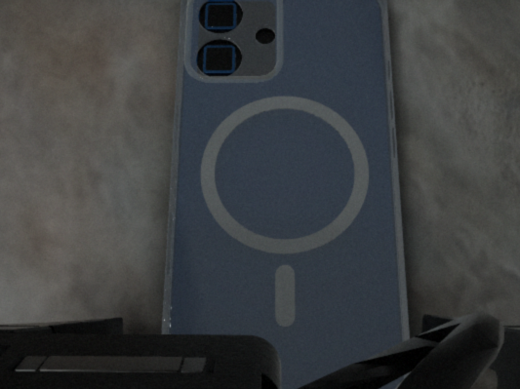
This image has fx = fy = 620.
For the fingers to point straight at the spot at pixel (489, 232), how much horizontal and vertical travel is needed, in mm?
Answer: Slide 72 mm right and 27 mm up.
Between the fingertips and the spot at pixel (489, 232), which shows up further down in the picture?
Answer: The fingertips are further down in the picture.
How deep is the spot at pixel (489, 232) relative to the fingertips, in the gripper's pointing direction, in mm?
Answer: That'd be 22 mm.
